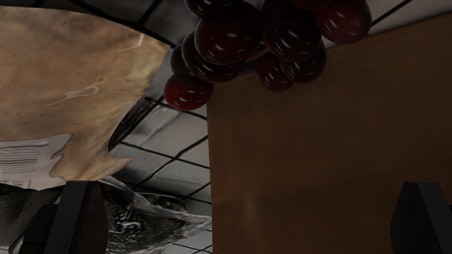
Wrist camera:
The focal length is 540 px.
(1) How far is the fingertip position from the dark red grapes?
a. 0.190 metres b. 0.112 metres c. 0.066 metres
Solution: c
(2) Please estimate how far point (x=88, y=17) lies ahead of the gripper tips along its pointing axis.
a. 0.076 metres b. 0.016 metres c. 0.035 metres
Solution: a
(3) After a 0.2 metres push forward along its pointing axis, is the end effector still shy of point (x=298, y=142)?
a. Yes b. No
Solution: b
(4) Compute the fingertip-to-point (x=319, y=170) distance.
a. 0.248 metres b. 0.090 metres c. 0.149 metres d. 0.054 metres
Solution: b
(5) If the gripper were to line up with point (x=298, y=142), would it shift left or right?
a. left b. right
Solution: b
